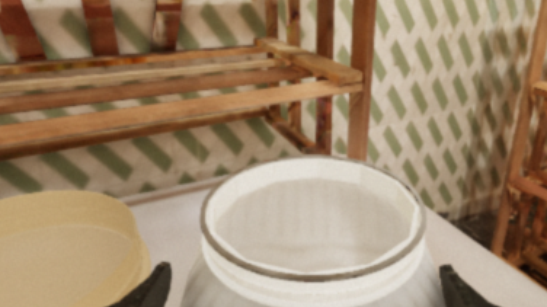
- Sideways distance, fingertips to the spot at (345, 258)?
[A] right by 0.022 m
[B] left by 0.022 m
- [A]
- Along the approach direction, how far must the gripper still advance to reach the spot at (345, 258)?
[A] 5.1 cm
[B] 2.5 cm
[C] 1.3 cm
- [A]
